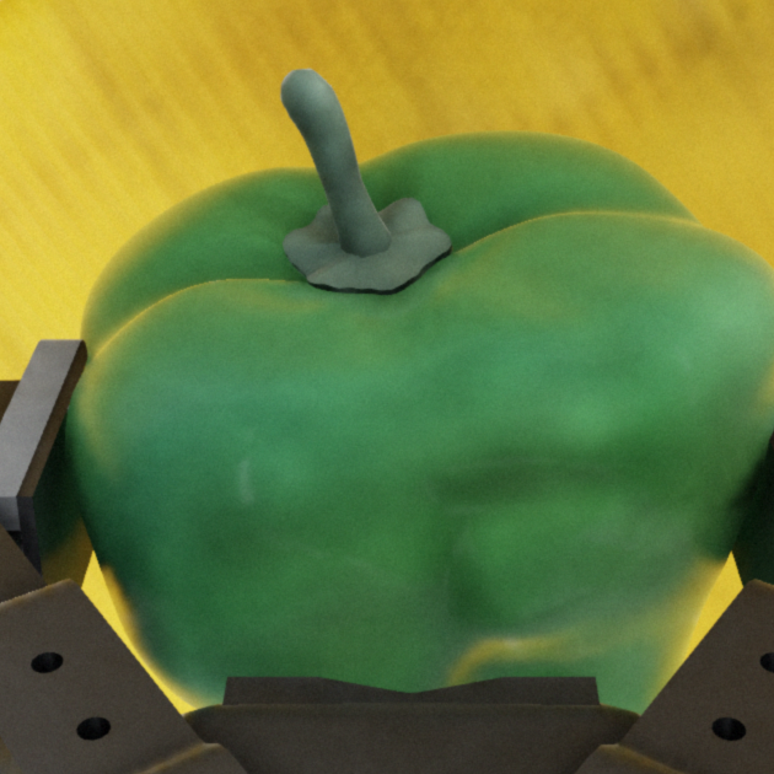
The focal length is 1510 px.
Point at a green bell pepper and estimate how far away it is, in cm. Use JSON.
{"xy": [477, 392], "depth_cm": 14.2}
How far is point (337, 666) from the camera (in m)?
0.158
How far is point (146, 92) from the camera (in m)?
0.252
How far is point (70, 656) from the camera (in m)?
0.119
